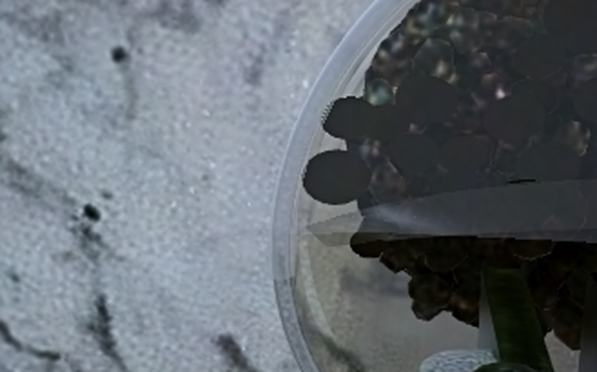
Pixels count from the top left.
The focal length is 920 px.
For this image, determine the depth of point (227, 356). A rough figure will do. 0.29 meters
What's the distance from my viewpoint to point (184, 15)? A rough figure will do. 0.26 meters
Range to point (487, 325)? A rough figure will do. 0.15 meters
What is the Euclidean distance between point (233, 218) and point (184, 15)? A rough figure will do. 0.06 meters
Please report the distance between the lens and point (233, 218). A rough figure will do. 0.28 meters
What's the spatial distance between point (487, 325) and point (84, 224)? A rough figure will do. 0.16 meters
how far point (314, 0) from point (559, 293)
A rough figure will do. 0.11 meters
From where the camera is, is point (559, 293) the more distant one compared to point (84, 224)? No
